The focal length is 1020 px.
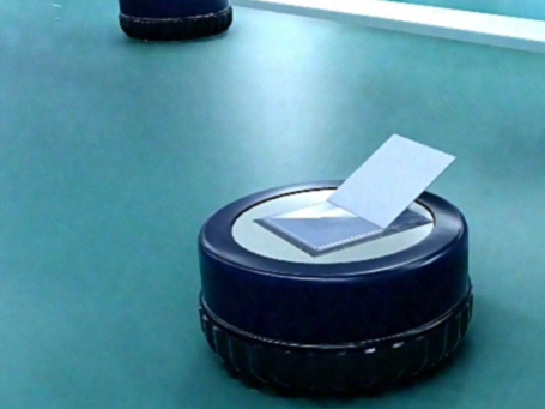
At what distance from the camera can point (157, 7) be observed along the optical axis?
1.619 ft

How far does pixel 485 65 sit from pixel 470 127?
0.301 feet

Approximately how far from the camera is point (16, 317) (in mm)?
231

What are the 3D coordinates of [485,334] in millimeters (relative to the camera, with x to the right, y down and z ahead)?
(44, 27, 207)

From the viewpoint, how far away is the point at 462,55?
0.445m

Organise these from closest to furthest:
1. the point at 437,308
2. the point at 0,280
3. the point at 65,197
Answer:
the point at 437,308
the point at 0,280
the point at 65,197

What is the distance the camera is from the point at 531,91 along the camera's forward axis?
0.383 meters

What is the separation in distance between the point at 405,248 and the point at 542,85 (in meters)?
0.223

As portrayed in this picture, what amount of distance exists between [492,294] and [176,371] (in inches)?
2.83

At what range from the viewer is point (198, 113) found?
0.380m

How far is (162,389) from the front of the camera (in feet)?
0.646

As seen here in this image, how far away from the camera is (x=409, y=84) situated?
403mm

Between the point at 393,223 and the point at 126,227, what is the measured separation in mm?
100

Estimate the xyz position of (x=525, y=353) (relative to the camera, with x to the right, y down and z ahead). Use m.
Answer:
(0.050, 0.029, 0.199)

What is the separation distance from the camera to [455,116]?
0.357 m

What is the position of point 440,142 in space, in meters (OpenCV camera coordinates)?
(0.055, -0.020, 0.331)

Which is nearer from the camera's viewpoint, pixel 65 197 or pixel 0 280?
pixel 0 280

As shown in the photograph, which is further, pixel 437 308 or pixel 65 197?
pixel 65 197

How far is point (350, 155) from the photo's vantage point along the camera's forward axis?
0.323 m

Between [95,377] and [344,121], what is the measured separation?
0.178 meters

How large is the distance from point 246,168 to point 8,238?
0.076 metres

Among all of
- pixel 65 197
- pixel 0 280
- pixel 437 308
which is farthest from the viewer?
pixel 65 197

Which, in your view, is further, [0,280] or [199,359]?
[0,280]
